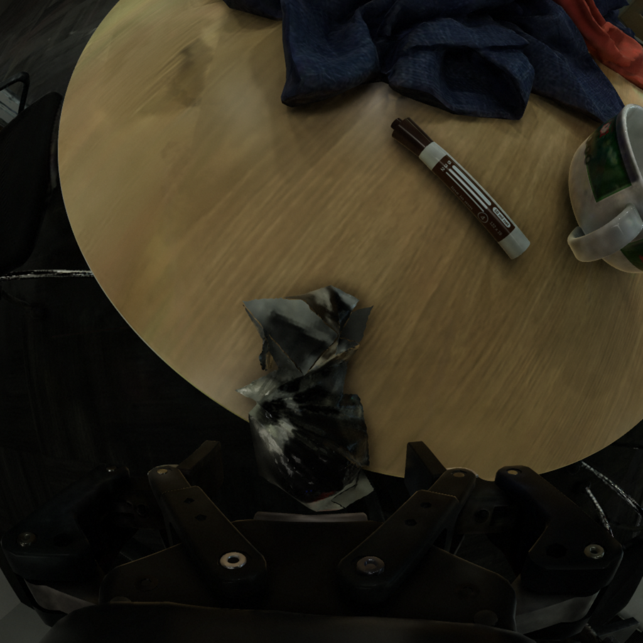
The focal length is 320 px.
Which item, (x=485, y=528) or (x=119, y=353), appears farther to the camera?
(x=119, y=353)

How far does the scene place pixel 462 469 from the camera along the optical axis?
0.305ft

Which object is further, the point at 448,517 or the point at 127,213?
the point at 127,213

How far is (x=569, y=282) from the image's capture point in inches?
7.37

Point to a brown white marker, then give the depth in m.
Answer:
[434, 159], 0.174 m

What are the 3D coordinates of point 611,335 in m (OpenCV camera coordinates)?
(0.244, 0.011, 0.186)

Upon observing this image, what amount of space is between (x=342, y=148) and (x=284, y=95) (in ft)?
0.175

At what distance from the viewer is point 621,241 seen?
0.116 metres

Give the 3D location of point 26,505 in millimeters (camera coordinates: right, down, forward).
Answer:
(-1486, 929, 892)

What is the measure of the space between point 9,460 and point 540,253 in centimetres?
199.0

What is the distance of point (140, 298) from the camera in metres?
0.187

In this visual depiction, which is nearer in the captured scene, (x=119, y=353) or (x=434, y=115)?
(x=434, y=115)

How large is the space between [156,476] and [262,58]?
0.945 feet

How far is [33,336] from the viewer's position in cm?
91.8

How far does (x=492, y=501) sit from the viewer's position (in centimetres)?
8.0

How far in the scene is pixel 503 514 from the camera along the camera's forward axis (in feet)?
0.259

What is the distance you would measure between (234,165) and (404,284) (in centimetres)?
13.7

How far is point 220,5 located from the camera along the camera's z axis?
0.196 m
